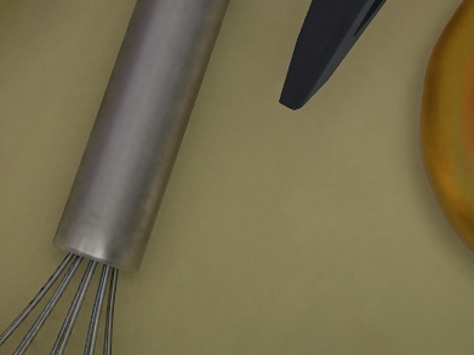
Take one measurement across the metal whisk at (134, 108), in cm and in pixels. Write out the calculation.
Actual span ≈ 1.8 cm
Endpoints: (103, 97), (186, 129)
Span in the image = √((186 − 103)² + (129 − 97)²) = 89 px
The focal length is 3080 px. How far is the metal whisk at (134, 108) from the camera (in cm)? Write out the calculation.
Distance = focal length × actual span / span in the image = 3080 × 1.8 / 89 = 62.3 cm
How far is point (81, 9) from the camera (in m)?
0.630
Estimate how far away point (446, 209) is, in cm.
59.4
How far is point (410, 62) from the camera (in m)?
0.624
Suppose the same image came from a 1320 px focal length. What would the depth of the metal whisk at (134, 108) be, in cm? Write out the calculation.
Distance = focal length × actual span / span in the image = 1320 × 1.8 / 89 = 26.7 cm
